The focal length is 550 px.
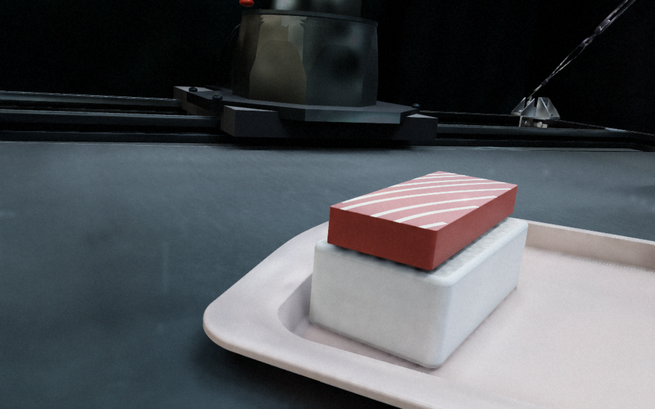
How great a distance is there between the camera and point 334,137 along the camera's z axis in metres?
0.444

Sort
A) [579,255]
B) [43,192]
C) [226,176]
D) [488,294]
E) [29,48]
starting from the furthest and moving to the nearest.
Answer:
[29,48], [226,176], [43,192], [579,255], [488,294]

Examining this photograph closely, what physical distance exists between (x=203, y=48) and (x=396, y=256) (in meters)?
0.581

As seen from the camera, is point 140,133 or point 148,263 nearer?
point 148,263

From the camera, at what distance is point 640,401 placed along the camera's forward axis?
11.9cm

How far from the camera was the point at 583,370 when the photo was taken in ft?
0.425

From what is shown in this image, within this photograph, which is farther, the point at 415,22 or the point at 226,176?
the point at 415,22

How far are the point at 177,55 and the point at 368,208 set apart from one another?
554 millimetres

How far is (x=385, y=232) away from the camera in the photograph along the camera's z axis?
0.405ft

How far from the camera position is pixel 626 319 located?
16.0cm

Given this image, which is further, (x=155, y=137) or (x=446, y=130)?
(x=446, y=130)

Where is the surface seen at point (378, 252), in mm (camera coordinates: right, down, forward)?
(12, 11, 125)

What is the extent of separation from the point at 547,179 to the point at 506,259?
0.268 m

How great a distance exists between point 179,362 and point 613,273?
6.23 inches

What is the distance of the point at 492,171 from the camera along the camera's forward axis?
1.358 ft

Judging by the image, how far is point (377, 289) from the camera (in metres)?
0.128

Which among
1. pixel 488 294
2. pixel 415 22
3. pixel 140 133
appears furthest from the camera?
pixel 415 22

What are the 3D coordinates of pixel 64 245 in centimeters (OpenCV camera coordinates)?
(-9.1, 1.4, 18.9)

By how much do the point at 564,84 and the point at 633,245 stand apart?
64.4cm

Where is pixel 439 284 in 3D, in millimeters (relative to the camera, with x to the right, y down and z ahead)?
(24, 17, 119)

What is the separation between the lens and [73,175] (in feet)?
0.959

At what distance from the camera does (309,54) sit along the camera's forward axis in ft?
1.457

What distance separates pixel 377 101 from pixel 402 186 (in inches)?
16.90
